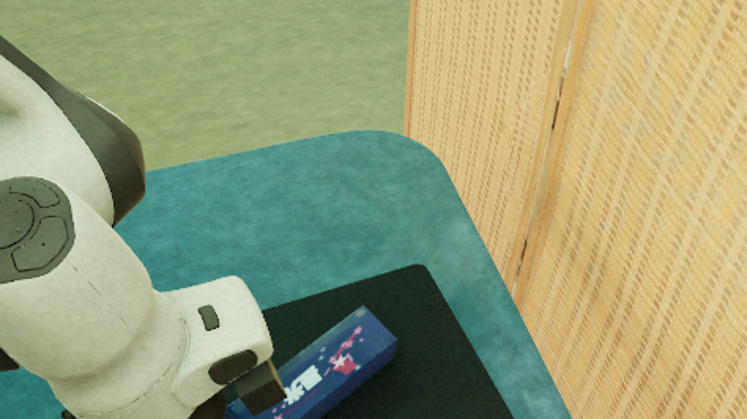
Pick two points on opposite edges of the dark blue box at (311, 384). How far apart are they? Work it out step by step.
Actual size ≈ 5.8 cm
Opposite edges: (290, 359), (331, 409)
Apparent size = √((331 - 290)² + (409 - 359)²) = 65 px
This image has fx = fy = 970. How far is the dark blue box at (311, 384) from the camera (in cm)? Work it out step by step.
Distance = focal length · actual size / apparent size = 970 · 5.8 / 65 = 86.6 cm
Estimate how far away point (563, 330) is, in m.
1.191
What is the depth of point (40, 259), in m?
0.500
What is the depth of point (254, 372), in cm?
62.1
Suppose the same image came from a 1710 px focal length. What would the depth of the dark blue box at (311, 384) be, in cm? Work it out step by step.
Distance = focal length · actual size / apparent size = 1710 · 5.8 / 65 = 152.6 cm
